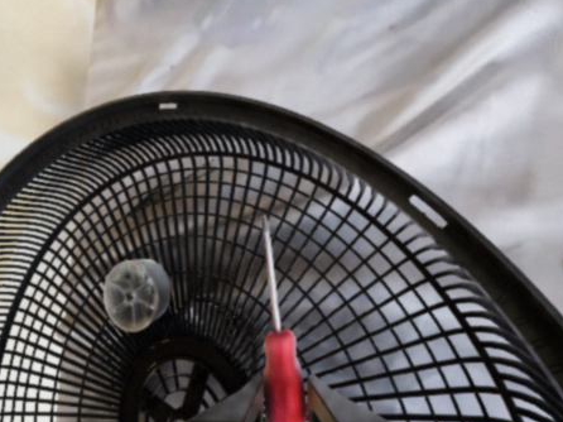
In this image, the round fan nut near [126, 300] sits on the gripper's left.
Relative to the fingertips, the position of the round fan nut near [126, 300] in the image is higher.
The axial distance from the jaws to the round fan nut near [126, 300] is 49 mm.
